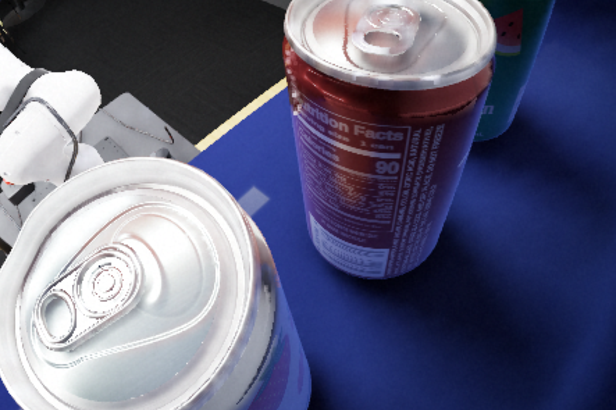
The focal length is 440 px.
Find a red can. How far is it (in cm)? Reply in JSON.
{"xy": [377, 149], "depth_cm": 10.5}
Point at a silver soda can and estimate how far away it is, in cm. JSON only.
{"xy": [184, 282], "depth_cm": 7.0}
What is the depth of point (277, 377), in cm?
8.2
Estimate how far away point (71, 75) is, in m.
0.71
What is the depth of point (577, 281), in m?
0.17
